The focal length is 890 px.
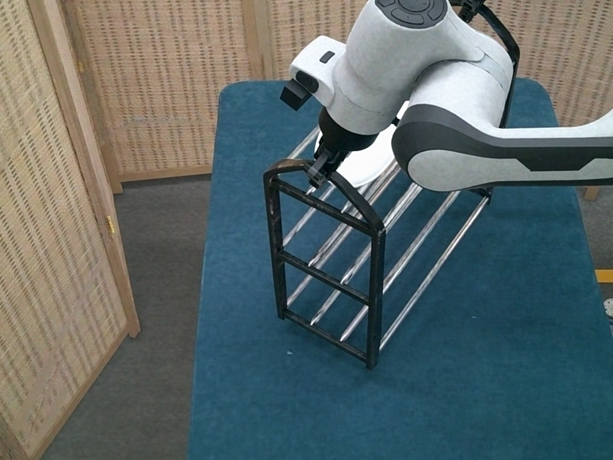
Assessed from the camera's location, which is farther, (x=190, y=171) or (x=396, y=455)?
(x=190, y=171)

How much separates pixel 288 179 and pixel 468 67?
34.30 inches

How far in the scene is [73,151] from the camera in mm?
1836

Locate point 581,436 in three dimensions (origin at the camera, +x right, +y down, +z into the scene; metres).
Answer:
(0.430, 0.323, 1.394)

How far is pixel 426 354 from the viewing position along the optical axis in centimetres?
149.1

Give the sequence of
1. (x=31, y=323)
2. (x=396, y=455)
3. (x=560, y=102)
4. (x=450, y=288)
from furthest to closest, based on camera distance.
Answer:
(x=560, y=102) > (x=31, y=323) > (x=450, y=288) > (x=396, y=455)

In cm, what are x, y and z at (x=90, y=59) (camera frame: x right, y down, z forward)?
(-56.2, -44.5, 232.6)

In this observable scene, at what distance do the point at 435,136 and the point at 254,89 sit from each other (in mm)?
1098

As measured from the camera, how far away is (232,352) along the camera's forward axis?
4.918ft

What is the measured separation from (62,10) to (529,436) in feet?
4.959

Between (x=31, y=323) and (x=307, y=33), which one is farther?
(x=307, y=33)

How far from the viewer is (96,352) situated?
223.2 centimetres

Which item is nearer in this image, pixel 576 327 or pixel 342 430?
pixel 342 430

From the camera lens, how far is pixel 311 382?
57.53 inches

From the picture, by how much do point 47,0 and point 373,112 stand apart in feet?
3.519

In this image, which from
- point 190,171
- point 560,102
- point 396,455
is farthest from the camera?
point 190,171

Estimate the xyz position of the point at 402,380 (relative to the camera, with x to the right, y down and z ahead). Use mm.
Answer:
(156, 246, 1461)

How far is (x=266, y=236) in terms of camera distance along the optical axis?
5.427 ft

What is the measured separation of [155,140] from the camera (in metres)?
2.577

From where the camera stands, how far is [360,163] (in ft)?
4.031

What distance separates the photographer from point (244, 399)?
1443 mm

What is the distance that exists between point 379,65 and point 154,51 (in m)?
1.530

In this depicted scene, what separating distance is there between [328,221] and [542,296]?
16.15 inches
